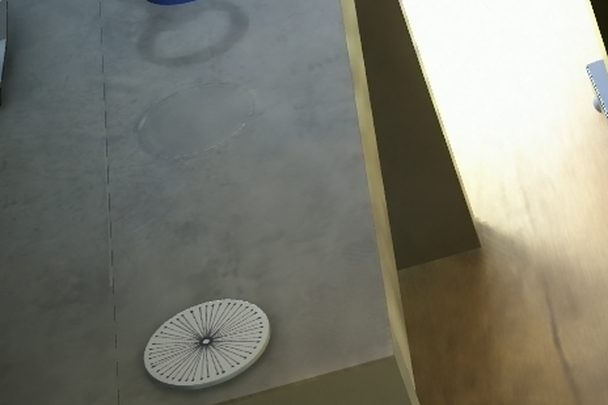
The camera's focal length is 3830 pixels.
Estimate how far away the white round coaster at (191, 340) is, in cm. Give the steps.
Physical size ≈ 10.5 cm
Edges: (148, 374), (265, 315)
Apparent size = √((265 − 148)² + (374 − 315)²) = 131 px
Depth = focal length × physical size ÷ apparent size = 3830 × 10.5 ÷ 131 = 307.0 cm
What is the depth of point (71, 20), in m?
3.516
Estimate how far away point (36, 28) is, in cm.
352.0
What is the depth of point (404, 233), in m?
4.328
